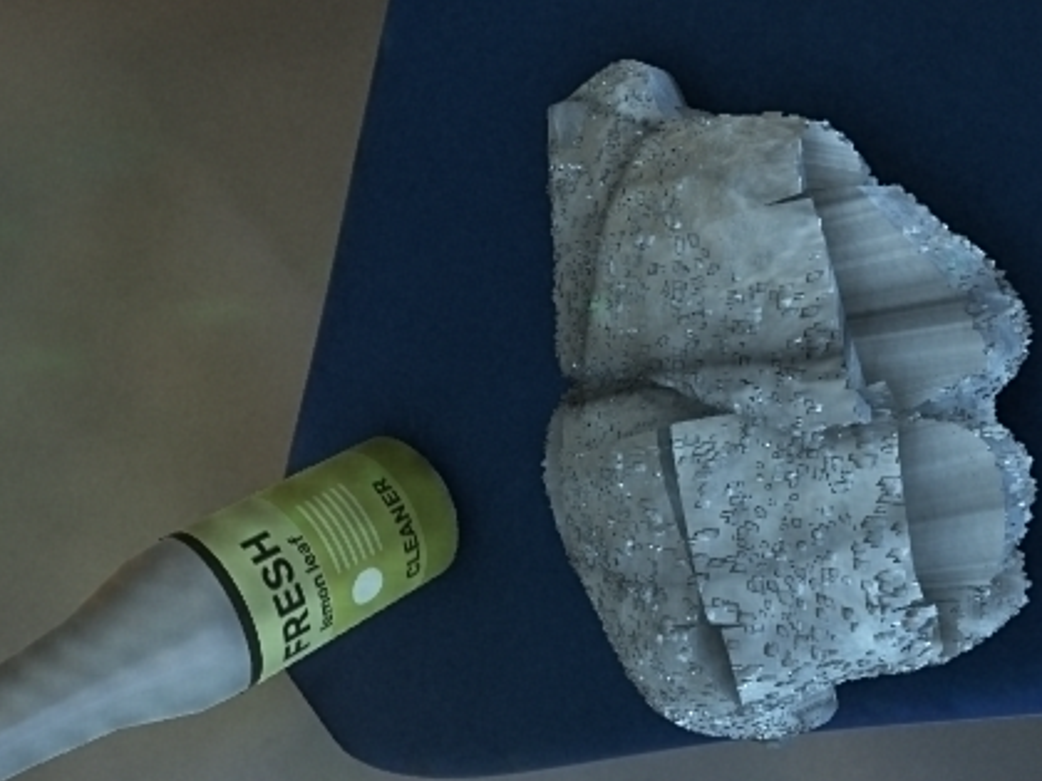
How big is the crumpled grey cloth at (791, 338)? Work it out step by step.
Real size ≈ 15.6 cm
Edge pixels: (784, 748), (795, 116)
Size in the image = √((795 − 784)² + (748 − 116)²) = 632 px
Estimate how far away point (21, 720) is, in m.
0.314
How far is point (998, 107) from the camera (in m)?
0.210
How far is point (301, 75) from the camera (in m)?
0.924
